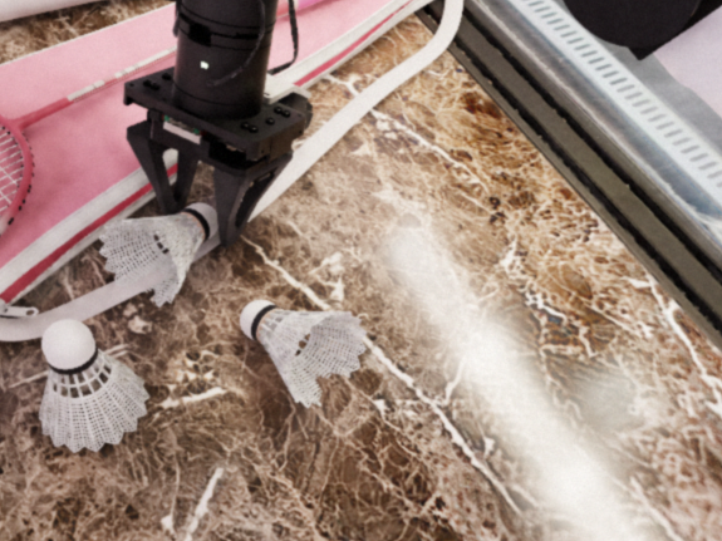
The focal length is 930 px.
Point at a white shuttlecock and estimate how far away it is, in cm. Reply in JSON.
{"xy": [200, 229], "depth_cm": 63.0}
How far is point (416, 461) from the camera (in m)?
0.549
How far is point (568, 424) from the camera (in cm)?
57.3
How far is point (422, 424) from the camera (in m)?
0.566
